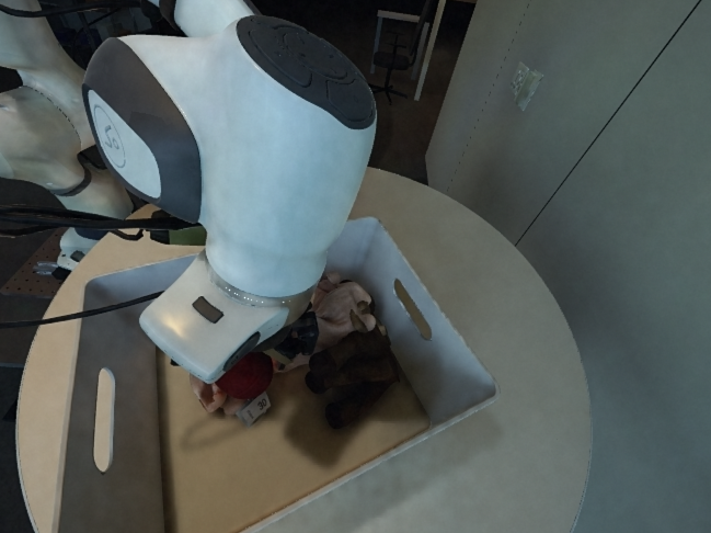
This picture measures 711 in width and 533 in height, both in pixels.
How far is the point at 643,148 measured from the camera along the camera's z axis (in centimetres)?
74.9

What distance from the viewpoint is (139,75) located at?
14.5 cm

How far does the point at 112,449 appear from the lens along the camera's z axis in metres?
0.277

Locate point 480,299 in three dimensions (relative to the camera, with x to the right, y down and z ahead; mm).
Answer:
(242, 66, 597)

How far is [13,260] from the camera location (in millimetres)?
727

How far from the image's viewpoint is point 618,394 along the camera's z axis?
0.711m

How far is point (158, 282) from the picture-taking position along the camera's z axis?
36.9 centimetres

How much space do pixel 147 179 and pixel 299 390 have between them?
1.156 feet

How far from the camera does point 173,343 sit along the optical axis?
0.179 m

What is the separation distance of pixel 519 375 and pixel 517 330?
8.9 centimetres

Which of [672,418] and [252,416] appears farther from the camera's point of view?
[672,418]

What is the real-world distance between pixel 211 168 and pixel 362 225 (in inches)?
12.86

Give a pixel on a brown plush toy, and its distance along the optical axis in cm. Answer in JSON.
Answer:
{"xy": [375, 348], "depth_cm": 42.5}

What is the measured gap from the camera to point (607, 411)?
730mm

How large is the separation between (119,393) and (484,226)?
0.762m

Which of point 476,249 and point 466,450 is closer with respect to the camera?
point 466,450

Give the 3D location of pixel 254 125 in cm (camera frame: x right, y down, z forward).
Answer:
(-4.2, -5.8, 12.3)

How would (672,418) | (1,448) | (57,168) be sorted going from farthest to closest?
(1,448) → (672,418) → (57,168)
